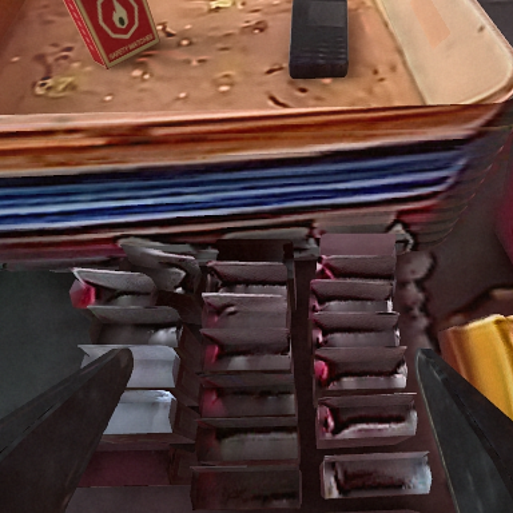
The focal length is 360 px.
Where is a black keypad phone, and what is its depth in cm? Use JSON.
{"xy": [327, 30], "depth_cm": 31.6}
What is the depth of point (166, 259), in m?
0.278
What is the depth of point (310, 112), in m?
0.179
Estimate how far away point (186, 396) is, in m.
0.262
